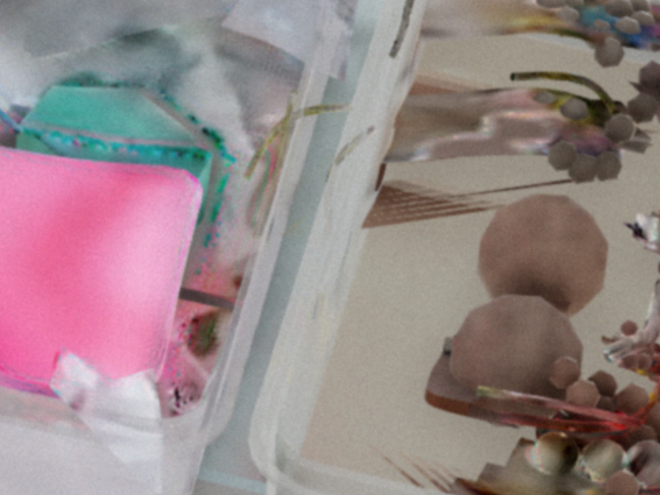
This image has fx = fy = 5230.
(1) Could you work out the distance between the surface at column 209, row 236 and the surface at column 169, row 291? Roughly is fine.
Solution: Roughly 4 centimetres.
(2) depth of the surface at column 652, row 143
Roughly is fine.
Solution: Roughly 97 centimetres.
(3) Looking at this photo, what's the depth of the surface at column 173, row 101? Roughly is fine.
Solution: Roughly 98 centimetres.
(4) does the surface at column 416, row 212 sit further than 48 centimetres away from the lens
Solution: Yes.
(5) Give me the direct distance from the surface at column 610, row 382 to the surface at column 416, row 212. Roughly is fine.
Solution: Roughly 6 centimetres.
